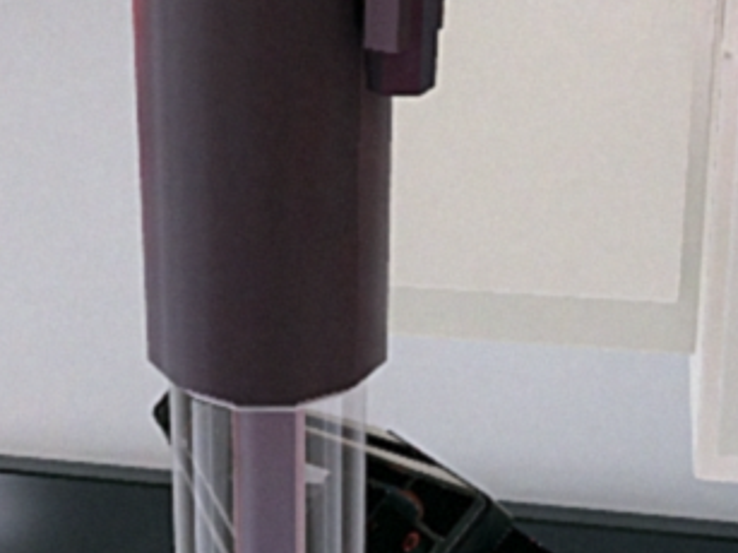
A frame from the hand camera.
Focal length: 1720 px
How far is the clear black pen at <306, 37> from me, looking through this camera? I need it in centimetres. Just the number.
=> 6.5
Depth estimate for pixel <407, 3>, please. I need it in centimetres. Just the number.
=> 6.5
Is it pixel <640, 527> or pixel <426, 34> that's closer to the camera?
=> pixel <426, 34>
